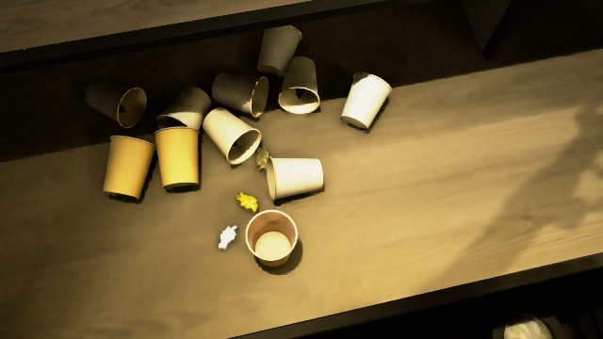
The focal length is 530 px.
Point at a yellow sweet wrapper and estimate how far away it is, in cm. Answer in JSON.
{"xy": [252, 206], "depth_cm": 90.4}
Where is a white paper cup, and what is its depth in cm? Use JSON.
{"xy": [286, 176], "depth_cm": 87.1}
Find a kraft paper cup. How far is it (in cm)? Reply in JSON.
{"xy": [176, 157], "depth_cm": 88.1}
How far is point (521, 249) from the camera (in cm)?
89.9
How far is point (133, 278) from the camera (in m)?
0.866
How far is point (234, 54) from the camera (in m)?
1.032
